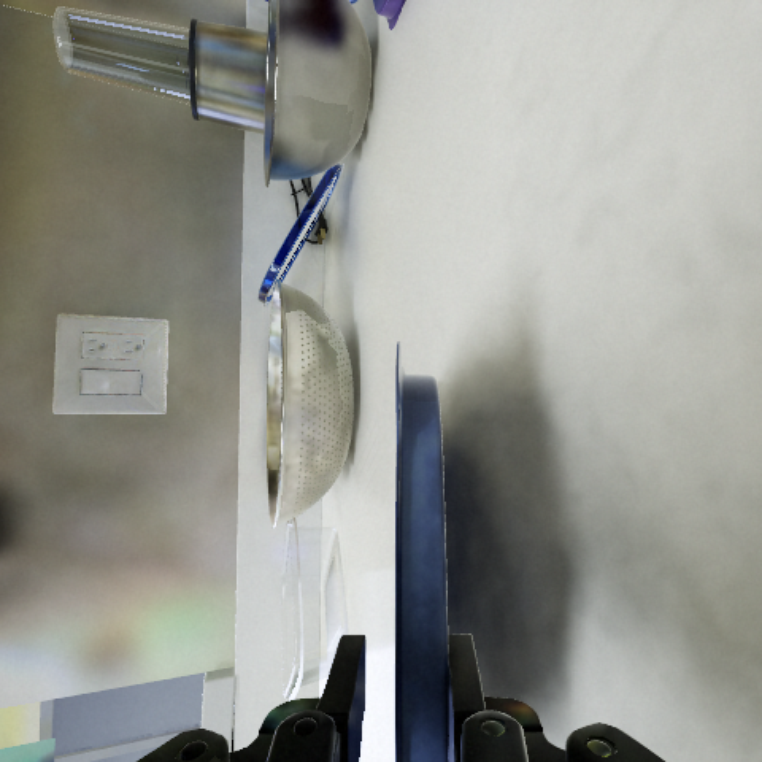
Work out how the tool tip must move in its own frame to touch the steel bowl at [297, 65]. Answer in centimetres. Round it. Count right and down and forward as positive. [-9, -34, 23]
Does the end effector need a leftward or rightward shift to align with the metal colander at [292, 429]? left
Along the tool's pointing axis, how far past the tip is the metal colander at [292, 429]? Answer in centimetres. Round it. 28
What side-to-side motion aligns the claw with the clear container at [302, 607]? Answer in centimetres. Round it. Use signs: + is right. -12
Looking at the wrist feed, should the fingers be moved up or down to point at the metal colander at [292, 429]? up
Distance the end effector must still advance to draw even with the clear container at [302, 607]? Answer in centimetres. Round it. 36
